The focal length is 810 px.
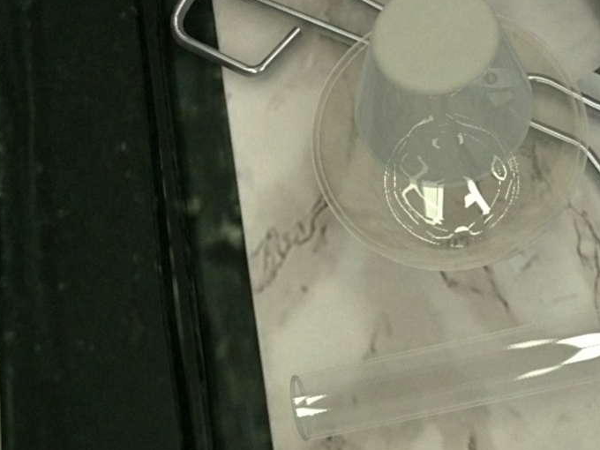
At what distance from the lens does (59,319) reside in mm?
282

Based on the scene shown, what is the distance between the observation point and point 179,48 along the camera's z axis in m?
0.318

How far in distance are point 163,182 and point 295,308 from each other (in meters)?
0.075

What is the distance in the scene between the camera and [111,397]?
27.1 centimetres

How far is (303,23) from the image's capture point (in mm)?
288

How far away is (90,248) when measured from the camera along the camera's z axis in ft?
0.940

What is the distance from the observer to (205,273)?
29.1 centimetres

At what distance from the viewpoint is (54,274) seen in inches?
11.29

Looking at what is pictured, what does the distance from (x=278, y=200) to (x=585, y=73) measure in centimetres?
11.2

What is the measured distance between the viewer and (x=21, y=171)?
30.1 centimetres

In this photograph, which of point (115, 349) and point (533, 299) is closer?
point (533, 299)

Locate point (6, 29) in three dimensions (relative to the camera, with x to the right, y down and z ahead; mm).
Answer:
(-116, -78, 320)

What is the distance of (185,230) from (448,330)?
0.325 feet

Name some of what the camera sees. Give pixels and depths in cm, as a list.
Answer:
- clear test tube (521, 350): 23.0 cm

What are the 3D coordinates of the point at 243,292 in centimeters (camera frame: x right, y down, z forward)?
(-2.0, 2.3, 28.6)

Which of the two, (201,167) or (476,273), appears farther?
(201,167)

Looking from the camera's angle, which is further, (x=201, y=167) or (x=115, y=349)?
(x=201, y=167)

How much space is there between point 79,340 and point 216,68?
0.372 ft
